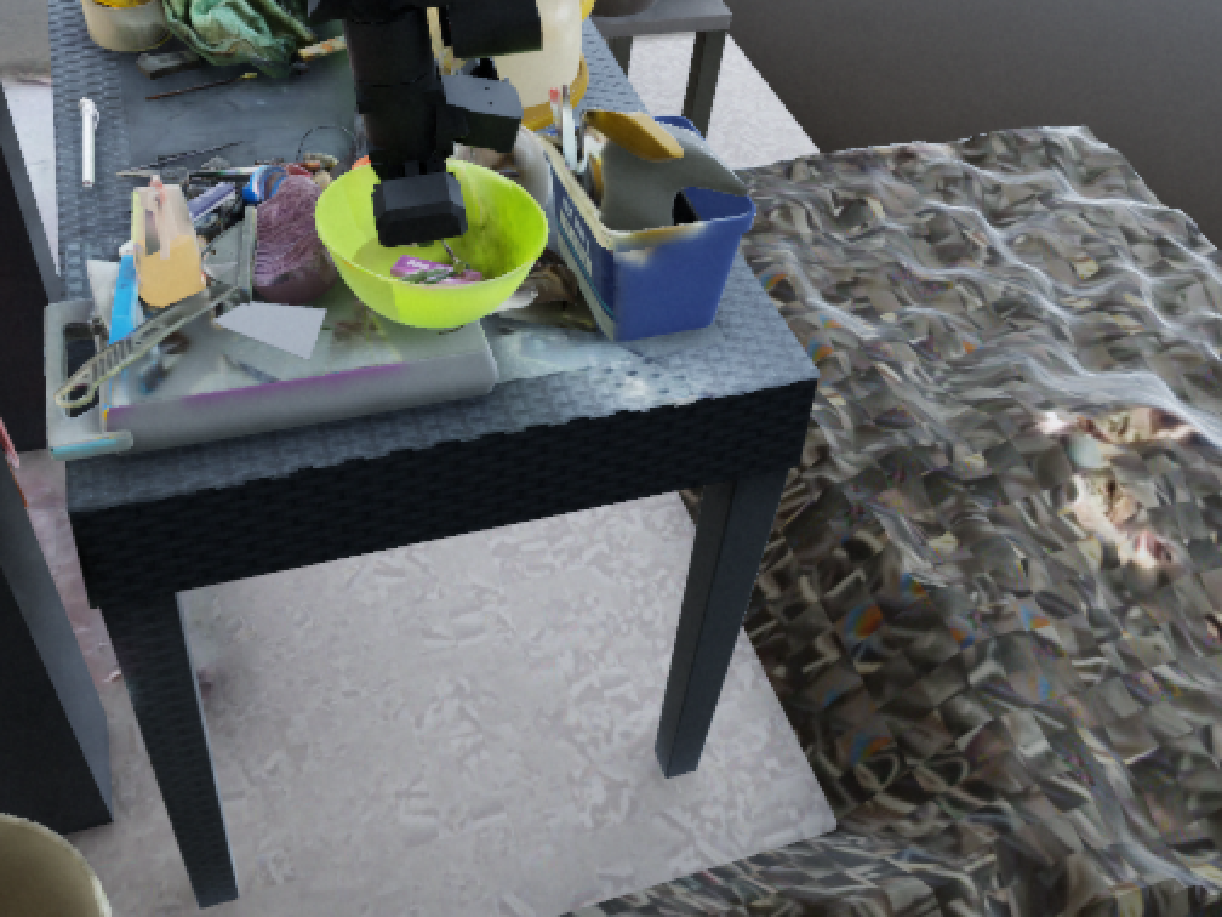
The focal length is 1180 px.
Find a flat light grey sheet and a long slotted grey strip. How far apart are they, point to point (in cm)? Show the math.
Flat light grey sheet: at (299, 328), depth ≈ 89.1 cm
Long slotted grey strip: at (151, 326), depth ≈ 85.2 cm
Gap in the image plane ≈ 9.6 cm
Depth gap = 89.1 - 85.2 = 3.9 cm
Straight-line distance = √(gap in the image plane² + depth gap²) = √(9.6² + 3.9²) = 10.4 cm
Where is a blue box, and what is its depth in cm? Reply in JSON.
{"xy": [675, 214], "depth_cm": 102.3}
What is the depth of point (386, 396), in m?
0.908
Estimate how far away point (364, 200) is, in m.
0.953
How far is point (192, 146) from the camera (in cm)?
116.1
